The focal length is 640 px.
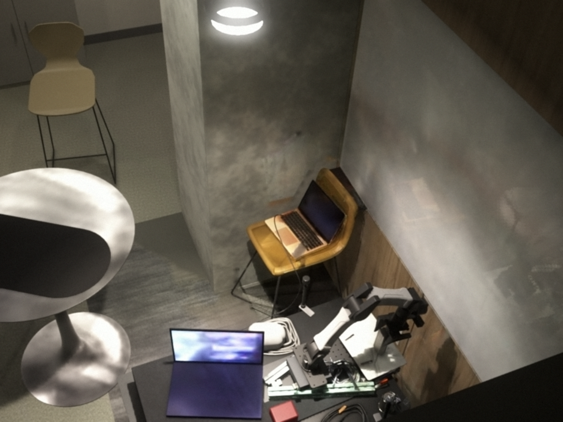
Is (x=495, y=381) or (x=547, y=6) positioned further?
(x=547, y=6)

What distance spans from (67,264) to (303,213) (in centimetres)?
128.4

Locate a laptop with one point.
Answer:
[201, 384]

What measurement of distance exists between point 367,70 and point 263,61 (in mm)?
487

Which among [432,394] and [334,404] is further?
[432,394]

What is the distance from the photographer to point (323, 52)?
3001 millimetres

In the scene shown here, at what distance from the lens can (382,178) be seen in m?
3.112

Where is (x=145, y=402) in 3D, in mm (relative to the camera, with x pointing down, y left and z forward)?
(728, 516, 2446)

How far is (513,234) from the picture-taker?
2254 mm

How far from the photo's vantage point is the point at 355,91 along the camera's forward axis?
315.1 centimetres

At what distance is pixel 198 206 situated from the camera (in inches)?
148.25

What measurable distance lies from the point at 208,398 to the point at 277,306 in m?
1.574

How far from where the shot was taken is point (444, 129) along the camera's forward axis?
98.24 inches

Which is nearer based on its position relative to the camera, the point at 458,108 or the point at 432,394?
the point at 458,108

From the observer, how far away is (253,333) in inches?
95.09

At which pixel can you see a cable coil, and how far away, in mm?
(343, 409), 2578 mm

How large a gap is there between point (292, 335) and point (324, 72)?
1.250 m

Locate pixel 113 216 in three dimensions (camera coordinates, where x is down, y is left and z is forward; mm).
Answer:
(24, 790, 3031)

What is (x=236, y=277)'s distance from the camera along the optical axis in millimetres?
3992
